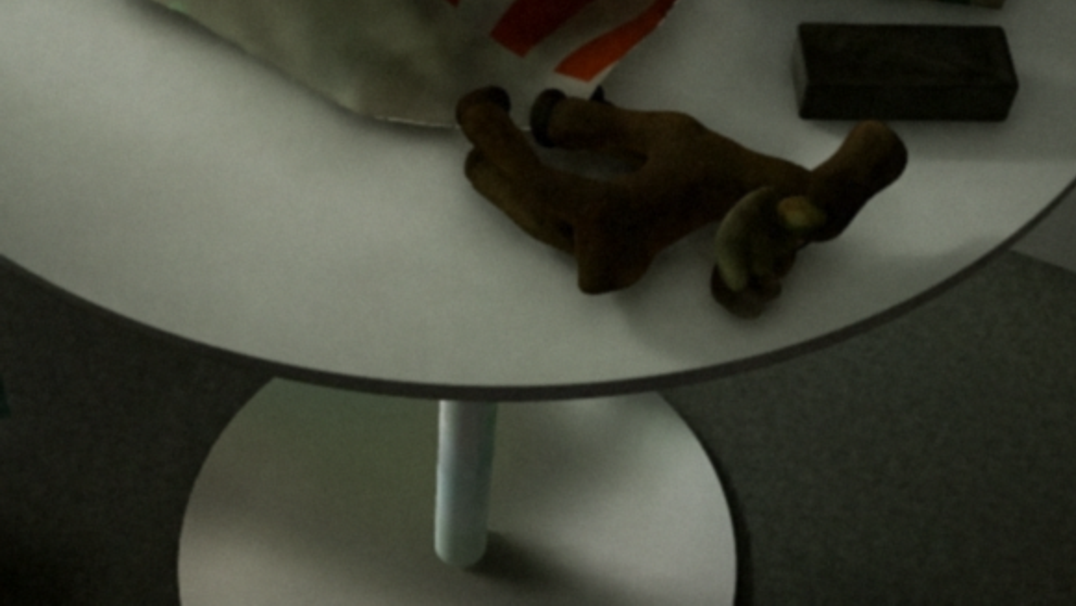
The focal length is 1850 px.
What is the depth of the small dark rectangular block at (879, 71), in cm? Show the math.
Real span ≈ 12.9 cm
Edge pixels: (791, 70), (1016, 73)
Apparent span = sqrt((1016 - 791)^2 + (73 - 70)^2) = 225 px
Distance = focal length * real span / apparent span = 1850 * 12.9 / 225 = 106.1 cm
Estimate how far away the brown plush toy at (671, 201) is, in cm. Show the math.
Real span ≈ 20.5 cm
Edge pixels: (466, 176), (848, 224)
Apparent span = sqrt((848 - 466)^2 + (224 - 176)^2) = 385 px
Distance = focal length * real span / apparent span = 1850 * 20.5 / 385 = 98.5 cm
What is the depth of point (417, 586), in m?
2.002
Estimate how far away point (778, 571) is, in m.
2.069
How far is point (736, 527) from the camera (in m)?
2.100
